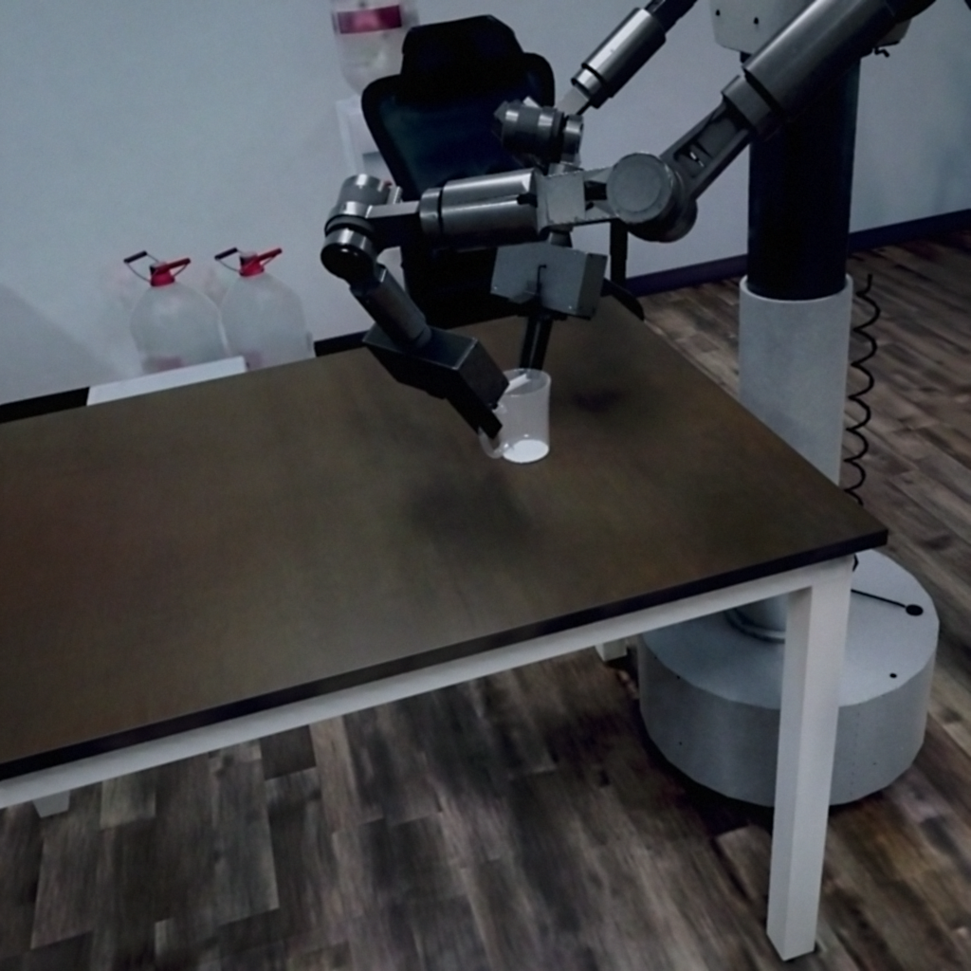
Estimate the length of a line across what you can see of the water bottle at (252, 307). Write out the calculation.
Actual size ≈ 25.1 cm
Opposite edges: (220, 315), (299, 296)
Size in pixels = √((299 - 220)² + (315 - 296)²) = 81 px
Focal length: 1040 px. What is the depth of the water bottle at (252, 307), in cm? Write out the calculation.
Depth = focal length · actual size / size in pixels = 1040 · 25.1 / 81 = 322.3 cm
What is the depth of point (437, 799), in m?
1.900
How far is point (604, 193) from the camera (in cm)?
100.1
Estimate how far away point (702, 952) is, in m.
1.580
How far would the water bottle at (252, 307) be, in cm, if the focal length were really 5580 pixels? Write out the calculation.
Depth = focal length · actual size / size in pixels = 5580 · 25.1 / 81 = 1729.1 cm
